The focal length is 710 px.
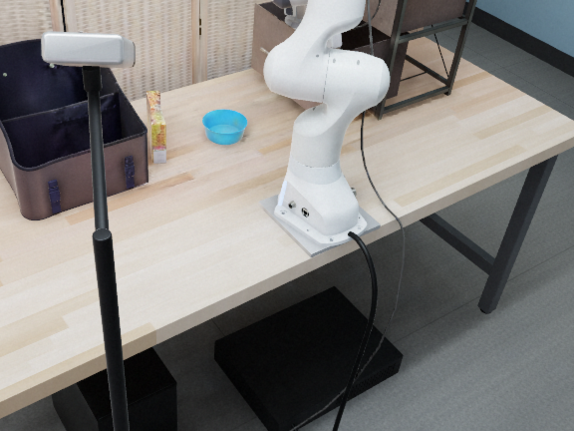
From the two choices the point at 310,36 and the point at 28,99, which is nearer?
the point at 310,36

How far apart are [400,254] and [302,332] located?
2.121ft

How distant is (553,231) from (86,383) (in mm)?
2063

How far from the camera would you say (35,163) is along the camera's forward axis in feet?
5.38

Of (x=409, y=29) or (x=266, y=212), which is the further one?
(x=409, y=29)

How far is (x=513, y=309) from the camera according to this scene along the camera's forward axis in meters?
2.57

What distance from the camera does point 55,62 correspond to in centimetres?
88.4

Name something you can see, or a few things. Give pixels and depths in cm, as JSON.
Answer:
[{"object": "blue bowl", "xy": [225, 132], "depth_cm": 187.4}]

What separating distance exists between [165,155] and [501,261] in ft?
4.08

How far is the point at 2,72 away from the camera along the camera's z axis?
1702 millimetres

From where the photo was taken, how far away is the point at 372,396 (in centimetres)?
221.7

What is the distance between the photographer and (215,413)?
2.12m

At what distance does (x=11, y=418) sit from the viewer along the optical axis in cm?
204.0

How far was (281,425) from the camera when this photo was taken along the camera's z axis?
2018 millimetres

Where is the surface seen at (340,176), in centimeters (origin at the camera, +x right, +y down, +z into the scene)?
(11.8, -8.7, 157.2)

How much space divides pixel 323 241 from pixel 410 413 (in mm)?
895

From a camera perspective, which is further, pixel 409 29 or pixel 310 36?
pixel 409 29

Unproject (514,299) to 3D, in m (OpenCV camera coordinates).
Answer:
(0.836, 0.309, 2.609)
